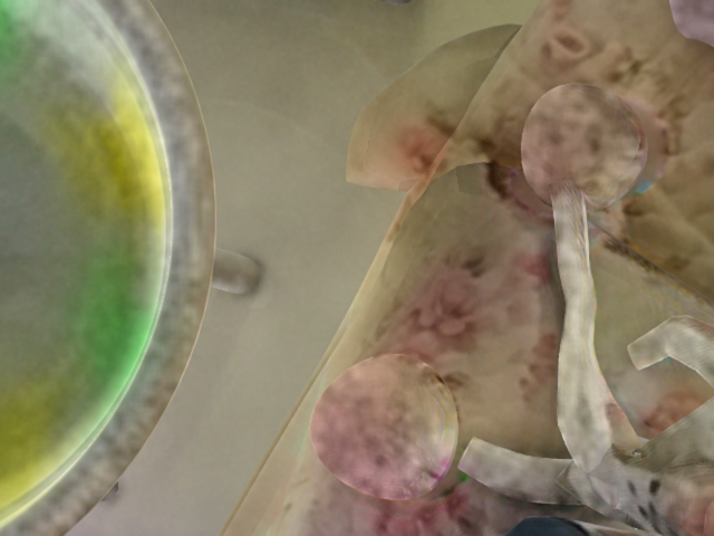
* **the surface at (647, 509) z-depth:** 3.8 ft
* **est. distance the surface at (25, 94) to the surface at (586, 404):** 1.6 ft
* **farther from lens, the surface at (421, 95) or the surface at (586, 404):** The surface at (421, 95)
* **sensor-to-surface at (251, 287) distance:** 5.9 ft
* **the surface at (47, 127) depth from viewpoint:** 4.9 ft
